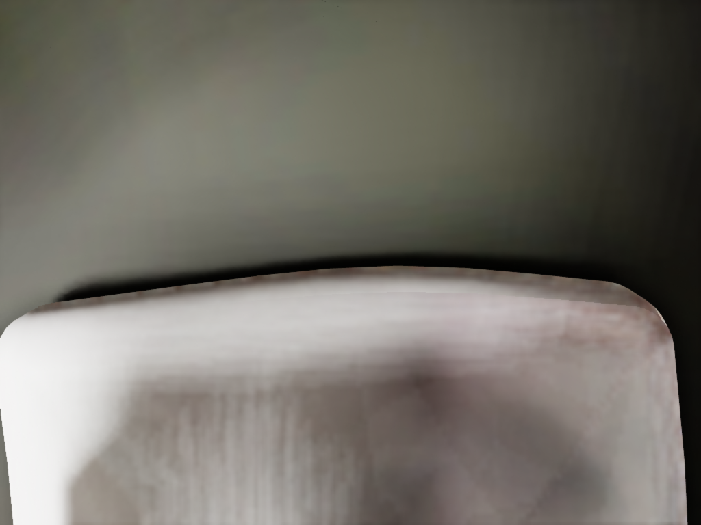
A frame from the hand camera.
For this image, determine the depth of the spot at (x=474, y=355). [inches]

~4.3 inches

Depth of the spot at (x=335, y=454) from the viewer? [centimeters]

~11.0 centimeters

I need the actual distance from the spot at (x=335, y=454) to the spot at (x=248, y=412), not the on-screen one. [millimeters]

~13 millimeters

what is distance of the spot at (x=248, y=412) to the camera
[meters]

~0.109 meters

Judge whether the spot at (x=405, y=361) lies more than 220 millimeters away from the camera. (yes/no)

No

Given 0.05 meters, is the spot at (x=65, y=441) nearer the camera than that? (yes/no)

No

